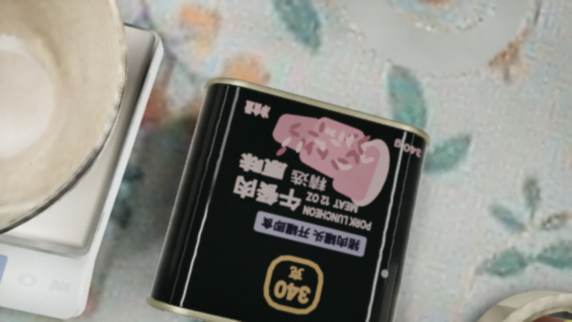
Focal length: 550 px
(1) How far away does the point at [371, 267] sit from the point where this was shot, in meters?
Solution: about 0.193 m
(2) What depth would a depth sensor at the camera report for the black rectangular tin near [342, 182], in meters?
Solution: about 0.197 m
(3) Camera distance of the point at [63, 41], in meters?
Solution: about 0.220 m
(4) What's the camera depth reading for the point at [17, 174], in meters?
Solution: about 0.212 m
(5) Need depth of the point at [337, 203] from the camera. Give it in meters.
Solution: about 0.196 m
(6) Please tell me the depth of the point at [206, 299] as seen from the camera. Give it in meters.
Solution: about 0.184 m
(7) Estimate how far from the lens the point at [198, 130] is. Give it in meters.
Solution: about 0.201 m
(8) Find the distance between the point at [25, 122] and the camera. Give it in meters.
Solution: about 0.218 m
